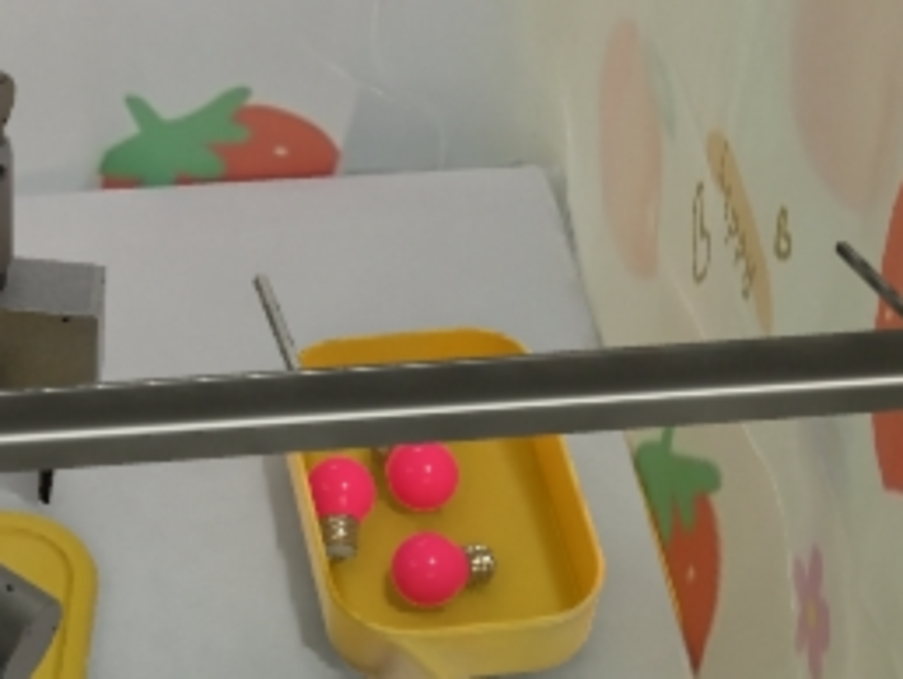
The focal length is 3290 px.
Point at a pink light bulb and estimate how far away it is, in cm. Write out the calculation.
Pixel: (435, 558)
Edge pixels: (392, 568), (497, 568)
Size in the image = 497 - 392 = 105 px
Real size ≈ 6.6 cm
Depth = focal length * real size / size in the image = 3290 * 6.6 / 105 = 206.8 cm
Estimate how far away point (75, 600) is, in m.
1.95
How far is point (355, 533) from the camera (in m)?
1.97
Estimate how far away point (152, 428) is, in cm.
77.2
